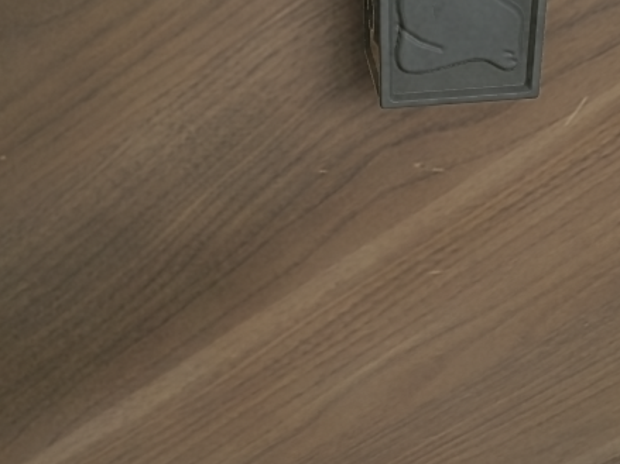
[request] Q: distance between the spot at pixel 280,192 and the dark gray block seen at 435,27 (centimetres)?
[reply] 11.6 centimetres.
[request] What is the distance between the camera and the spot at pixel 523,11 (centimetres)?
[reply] 29.4 centimetres.
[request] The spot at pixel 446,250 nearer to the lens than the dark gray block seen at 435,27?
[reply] No.
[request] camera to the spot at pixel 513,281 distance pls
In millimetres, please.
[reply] 414 millimetres.
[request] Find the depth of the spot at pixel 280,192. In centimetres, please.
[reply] 38.3 centimetres.
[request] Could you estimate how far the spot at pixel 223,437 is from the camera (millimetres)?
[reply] 457 millimetres.
